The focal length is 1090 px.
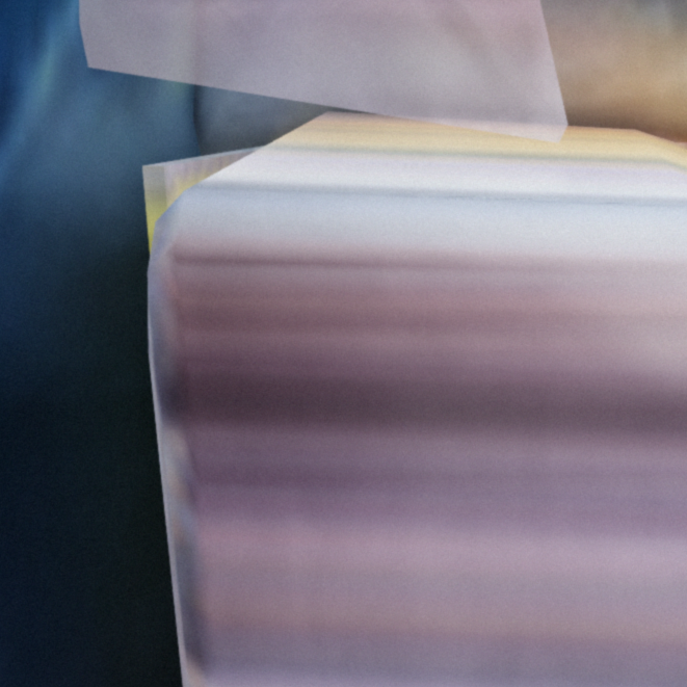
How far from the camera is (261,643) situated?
0.251ft

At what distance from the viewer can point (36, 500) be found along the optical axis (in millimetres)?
123

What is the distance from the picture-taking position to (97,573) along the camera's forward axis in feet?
0.433

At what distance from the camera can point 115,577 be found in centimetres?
13.5

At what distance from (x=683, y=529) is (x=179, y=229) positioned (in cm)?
3.9

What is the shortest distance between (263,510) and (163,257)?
1.9 centimetres

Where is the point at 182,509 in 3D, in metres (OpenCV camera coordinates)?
(-0.011, 0.012, 0.078)

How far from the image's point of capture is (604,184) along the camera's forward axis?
0.265 ft

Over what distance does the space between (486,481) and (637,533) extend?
1.1cm

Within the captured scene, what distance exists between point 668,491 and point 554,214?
0.066 ft

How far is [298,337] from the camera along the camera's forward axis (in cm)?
7.3

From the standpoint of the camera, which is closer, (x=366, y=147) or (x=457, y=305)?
(x=457, y=305)

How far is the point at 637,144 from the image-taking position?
0.104m

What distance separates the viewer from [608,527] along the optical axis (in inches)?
2.83

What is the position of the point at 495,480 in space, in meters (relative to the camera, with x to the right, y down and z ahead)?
(0.010, 0.009, 0.073)

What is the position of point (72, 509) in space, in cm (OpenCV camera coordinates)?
(-3.1, 1.9, 12.8)

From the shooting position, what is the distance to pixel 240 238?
0.073m

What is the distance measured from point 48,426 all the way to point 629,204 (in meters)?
0.075
